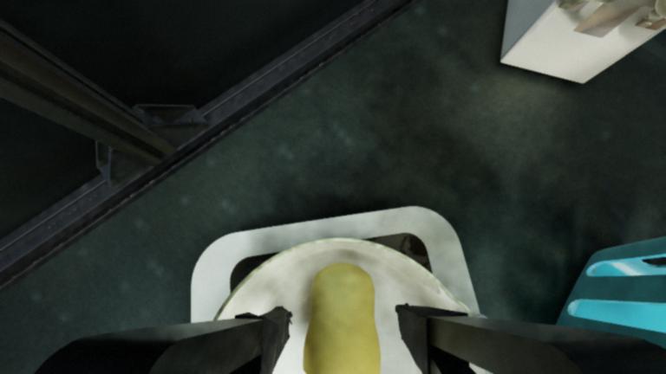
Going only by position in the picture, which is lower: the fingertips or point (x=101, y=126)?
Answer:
the fingertips
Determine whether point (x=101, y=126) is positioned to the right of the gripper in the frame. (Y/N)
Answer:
N
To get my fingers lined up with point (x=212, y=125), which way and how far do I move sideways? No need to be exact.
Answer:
4 inches left
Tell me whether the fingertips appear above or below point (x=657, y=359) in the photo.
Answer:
above
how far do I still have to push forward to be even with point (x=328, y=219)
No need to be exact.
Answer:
~1 inch
